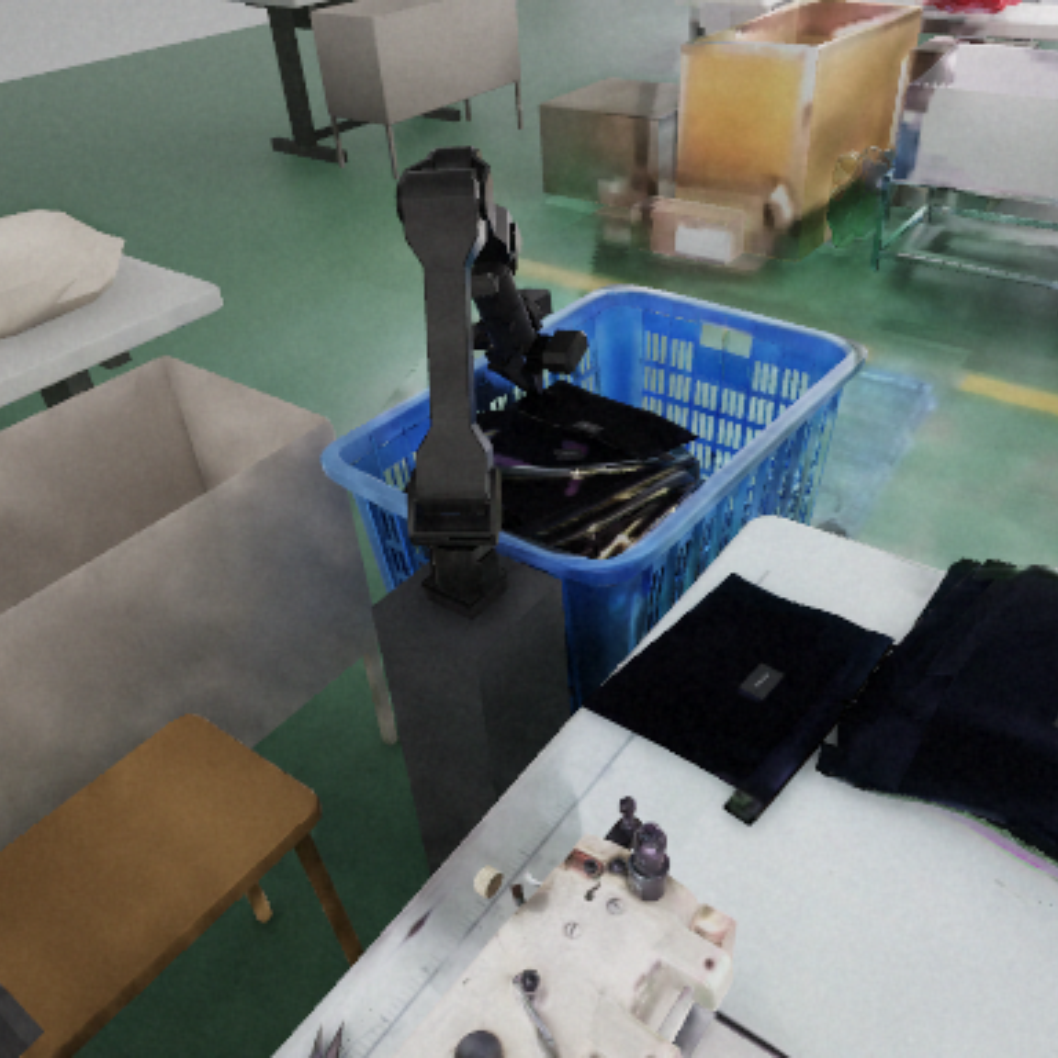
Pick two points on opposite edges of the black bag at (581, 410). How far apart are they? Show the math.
Real span ≈ 22.0 cm
Edges: (529, 390), (677, 447)
Span in the image = sqrt((677 - 529)^2 + (447 - 390)^2) = 159 px
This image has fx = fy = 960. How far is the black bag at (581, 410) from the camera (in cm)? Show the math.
Distance from the camera = focal length * real span / span in the image = 960 * 22.0 / 159 = 132.8 cm
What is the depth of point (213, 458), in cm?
164.5
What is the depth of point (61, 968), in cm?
95.9
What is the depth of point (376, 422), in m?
1.34
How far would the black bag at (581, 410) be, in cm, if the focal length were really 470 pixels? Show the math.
Distance from the camera = focal length * real span / span in the image = 470 * 22.0 / 159 = 65.0 cm
